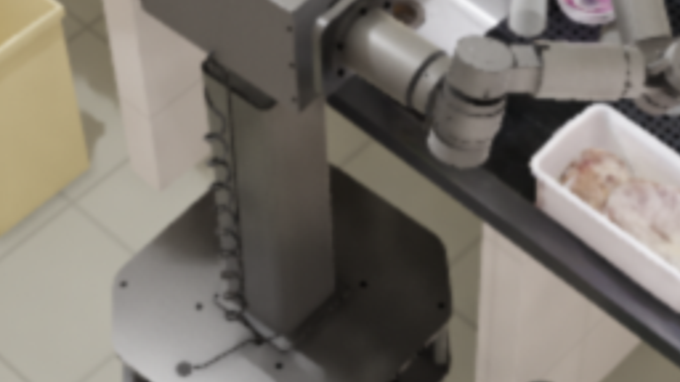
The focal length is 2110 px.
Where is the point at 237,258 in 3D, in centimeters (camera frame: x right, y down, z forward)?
(-16.8, 11.1, 348.9)

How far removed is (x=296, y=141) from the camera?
3.28m

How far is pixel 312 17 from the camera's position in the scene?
9.548 feet

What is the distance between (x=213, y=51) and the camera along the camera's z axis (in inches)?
121.57

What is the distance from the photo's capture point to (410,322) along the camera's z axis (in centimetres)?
367.6

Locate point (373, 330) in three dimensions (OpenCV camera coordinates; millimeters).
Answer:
(58, 241, 3668)

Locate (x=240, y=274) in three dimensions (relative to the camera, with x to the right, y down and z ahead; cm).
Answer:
(-16.8, 14.1, 359.6)

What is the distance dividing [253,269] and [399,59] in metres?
0.77

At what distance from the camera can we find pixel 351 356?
11.934 feet

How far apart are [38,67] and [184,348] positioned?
2.377 feet

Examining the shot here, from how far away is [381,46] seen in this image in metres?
2.89

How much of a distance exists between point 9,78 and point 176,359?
2.350 feet

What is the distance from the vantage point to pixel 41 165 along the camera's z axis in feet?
13.99

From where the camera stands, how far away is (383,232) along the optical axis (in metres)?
3.79

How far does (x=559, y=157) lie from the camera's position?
10.422 feet

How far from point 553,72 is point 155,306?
113.8cm
